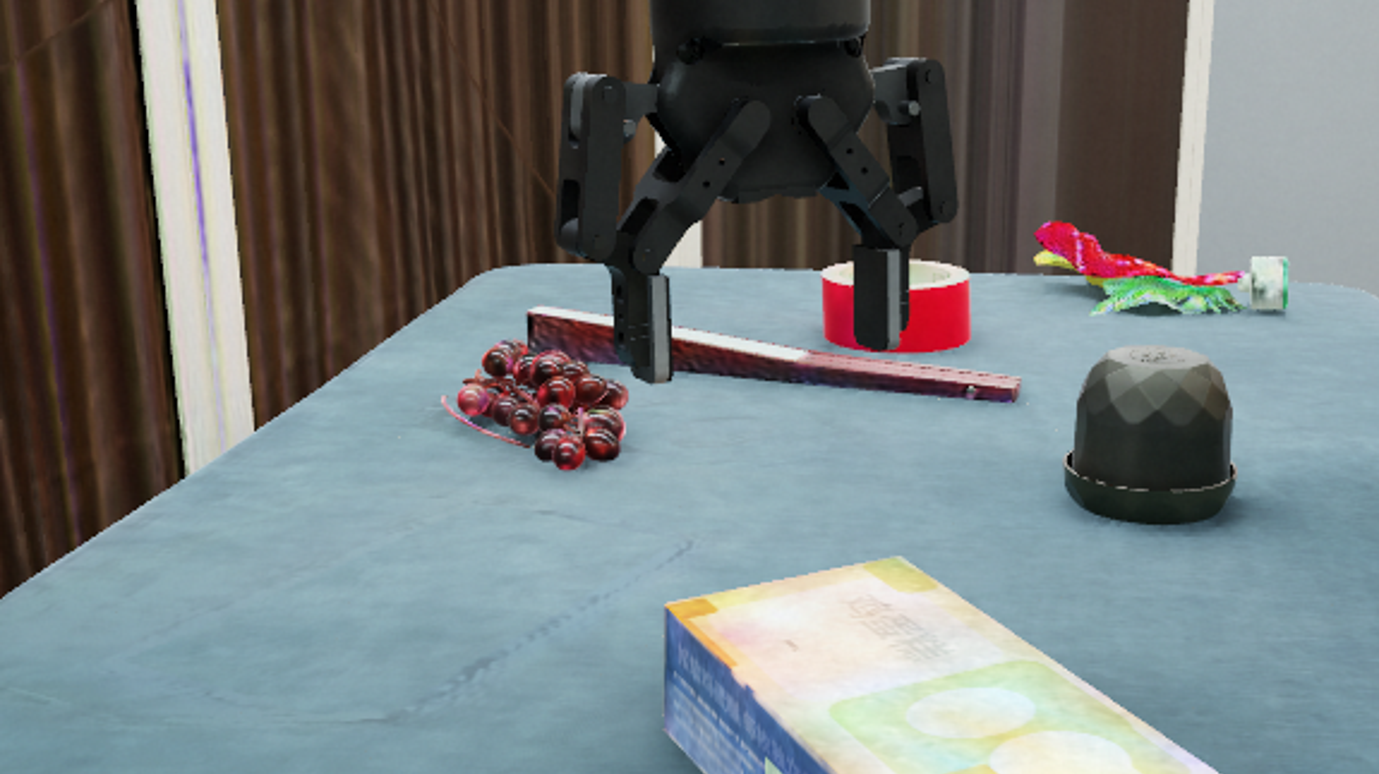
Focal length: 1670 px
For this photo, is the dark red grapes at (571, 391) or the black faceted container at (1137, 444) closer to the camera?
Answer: the black faceted container
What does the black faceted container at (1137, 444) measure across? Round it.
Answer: 3in
